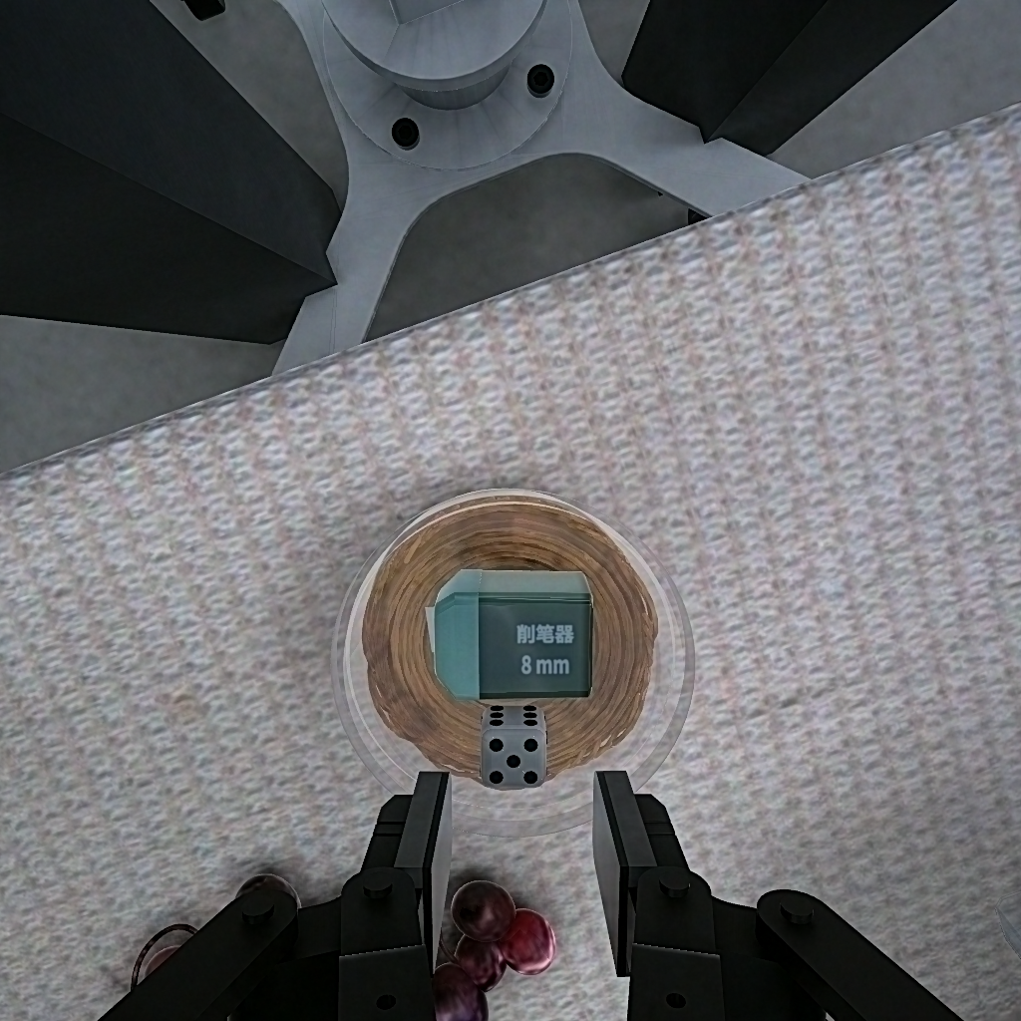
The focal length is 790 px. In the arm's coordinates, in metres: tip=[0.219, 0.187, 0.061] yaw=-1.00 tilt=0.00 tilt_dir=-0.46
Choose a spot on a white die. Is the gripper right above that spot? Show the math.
White die: at (503, 763)
Going straight down, the gripper lands at: (521, 765)
Gap right in the picture ≈ -0.004 m
Gap up in the picture ≈ 0.009 m
Picture right, in the arm's axes = (cos(yaw), sin(yaw)) = (cos(-1.00), sin(-1.00)) = (0.540, -0.841)
Picture up, in the arm's axes = (-sin(yaw), cos(yaw)) = (0.841, 0.540)
Move = gap right · picture right + gap up · picture up = -0.004 · (0.540, -0.841) + 0.009 · (0.841, 0.540) = (0.005, 0.008) m
New position = tip + move = (0.219, 0.187) + (0.005, 0.008) = (0.224, 0.195) m
Length of the move = √(0.005² + 0.008²) = 0.009 m
Lined up (within 0.02 m)? 0.009 < 0.02, so yes
